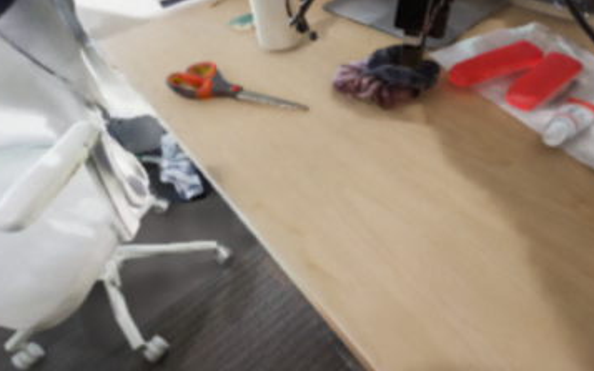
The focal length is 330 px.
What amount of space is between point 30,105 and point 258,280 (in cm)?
76.5

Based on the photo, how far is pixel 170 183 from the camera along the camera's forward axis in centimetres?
142.6

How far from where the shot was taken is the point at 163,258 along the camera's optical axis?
1.194 metres

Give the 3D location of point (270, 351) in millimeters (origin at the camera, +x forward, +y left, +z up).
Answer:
(936, 69, -474)

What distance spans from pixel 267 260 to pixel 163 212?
19.07 inches

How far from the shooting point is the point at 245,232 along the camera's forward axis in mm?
1216

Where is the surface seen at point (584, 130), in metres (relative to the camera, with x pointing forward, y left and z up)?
(0.314, -0.302, 0.057)

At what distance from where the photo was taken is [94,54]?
0.660 meters

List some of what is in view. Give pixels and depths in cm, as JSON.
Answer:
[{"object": "mauve scrunchie", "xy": [348, 85], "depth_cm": 39.9}, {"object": "chair", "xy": [34, 263], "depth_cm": 67.7}, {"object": "red case", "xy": [495, 67], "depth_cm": 37.4}]

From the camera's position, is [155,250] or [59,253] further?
[155,250]

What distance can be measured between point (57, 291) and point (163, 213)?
26.83 inches

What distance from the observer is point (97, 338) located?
1044 mm

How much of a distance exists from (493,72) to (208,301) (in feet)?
3.271

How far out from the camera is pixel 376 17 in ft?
1.726

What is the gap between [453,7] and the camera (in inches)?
20.37

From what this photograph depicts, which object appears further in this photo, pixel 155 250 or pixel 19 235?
pixel 155 250

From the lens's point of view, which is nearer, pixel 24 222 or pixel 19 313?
pixel 24 222

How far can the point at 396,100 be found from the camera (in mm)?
376
